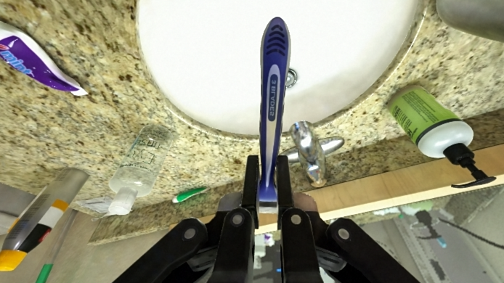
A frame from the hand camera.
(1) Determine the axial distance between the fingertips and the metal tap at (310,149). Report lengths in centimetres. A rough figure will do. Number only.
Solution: 16
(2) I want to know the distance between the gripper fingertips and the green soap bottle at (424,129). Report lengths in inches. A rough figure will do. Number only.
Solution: 11
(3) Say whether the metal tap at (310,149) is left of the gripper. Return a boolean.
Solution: False
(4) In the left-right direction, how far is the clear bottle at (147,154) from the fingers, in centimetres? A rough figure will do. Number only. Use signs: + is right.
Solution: -20
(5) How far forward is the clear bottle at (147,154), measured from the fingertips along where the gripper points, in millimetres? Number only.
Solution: 148
